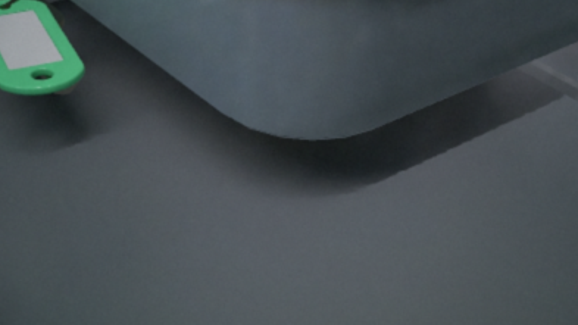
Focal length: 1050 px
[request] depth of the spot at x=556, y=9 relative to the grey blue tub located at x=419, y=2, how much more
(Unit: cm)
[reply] 3.8
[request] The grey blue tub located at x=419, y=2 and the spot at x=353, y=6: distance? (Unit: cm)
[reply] 1.9
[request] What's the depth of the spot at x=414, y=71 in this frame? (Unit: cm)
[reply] 24.4
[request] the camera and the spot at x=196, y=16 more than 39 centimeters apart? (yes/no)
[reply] no
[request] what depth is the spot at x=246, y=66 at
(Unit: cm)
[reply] 23.4
